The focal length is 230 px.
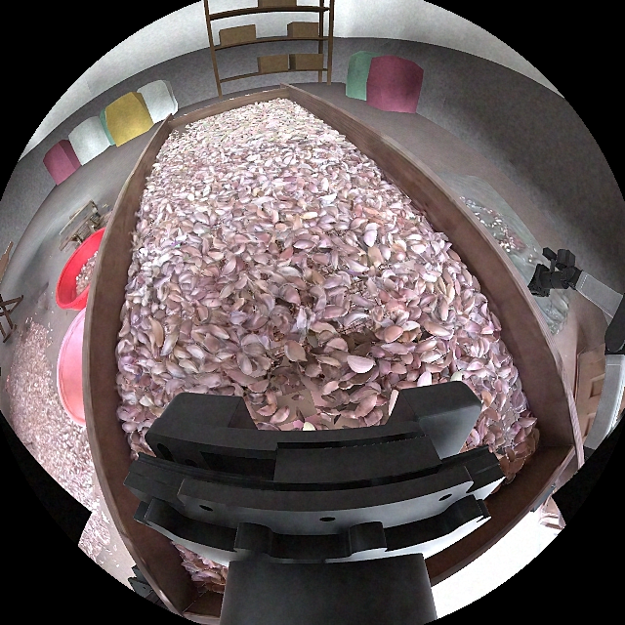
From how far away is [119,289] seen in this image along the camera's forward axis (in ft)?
0.80

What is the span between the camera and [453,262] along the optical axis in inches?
9.96

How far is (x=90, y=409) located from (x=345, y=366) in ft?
0.89

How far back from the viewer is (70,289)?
22.32 inches

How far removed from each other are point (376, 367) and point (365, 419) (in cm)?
5.1

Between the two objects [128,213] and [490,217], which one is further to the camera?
[490,217]

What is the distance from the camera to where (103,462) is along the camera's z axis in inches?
4.68

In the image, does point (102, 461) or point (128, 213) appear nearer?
point (102, 461)

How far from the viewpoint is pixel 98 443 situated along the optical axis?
0.12 meters

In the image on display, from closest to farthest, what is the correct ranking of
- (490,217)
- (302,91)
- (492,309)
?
(492,309), (302,91), (490,217)

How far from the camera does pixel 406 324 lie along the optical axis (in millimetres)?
221

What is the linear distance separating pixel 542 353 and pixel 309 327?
0.27 meters

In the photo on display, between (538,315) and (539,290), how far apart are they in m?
0.60

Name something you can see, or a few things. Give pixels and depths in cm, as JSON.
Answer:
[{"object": "red plastic basin", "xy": [66, 302], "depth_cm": 52.1}, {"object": "brown wooden tray", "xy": [527, 344], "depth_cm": 18.0}]

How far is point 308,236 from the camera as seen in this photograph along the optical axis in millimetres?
269

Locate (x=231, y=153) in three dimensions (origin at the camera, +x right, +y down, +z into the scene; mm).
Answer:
(-182, -358, 406)

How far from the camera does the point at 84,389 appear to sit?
5.64 inches

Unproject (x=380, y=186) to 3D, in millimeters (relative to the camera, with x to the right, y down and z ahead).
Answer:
(114, -212, 332)
